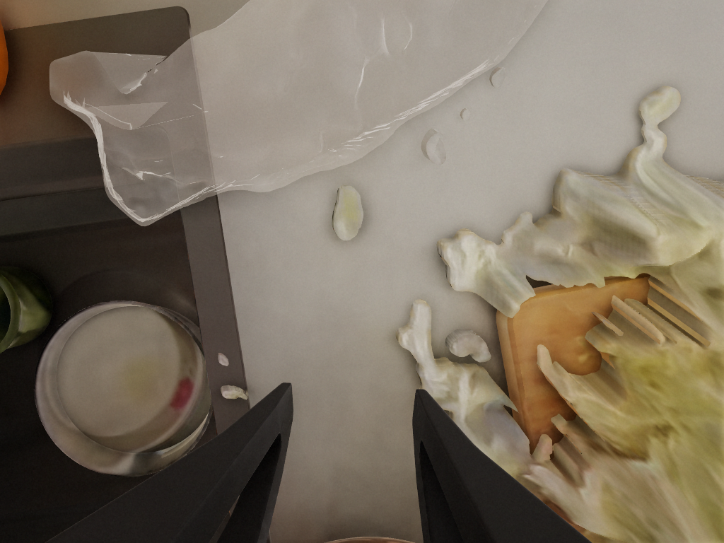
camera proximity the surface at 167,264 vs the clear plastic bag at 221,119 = clear plastic bag at 221,119
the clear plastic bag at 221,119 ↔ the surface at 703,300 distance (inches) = 10
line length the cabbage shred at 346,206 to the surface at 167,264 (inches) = 12
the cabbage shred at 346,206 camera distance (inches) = 7
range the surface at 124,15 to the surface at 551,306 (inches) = 11
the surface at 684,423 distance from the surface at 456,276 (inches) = 5
